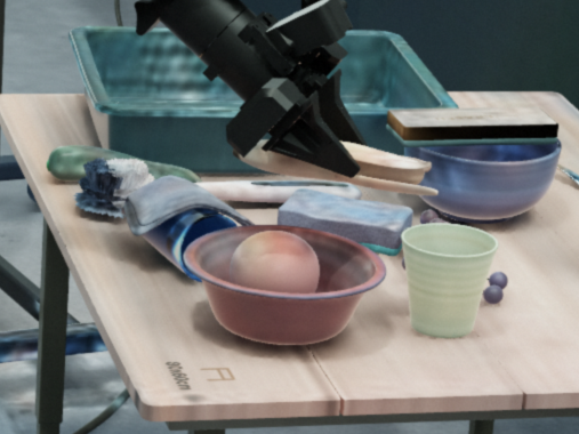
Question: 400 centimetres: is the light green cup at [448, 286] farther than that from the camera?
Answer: no

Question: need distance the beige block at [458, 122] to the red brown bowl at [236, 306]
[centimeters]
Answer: 41

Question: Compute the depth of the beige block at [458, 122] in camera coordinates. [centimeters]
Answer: 263

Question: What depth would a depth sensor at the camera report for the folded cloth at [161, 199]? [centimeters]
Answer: 248

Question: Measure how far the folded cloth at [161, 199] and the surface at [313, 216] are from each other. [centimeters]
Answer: 16

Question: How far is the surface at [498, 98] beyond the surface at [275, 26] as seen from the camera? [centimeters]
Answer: 70

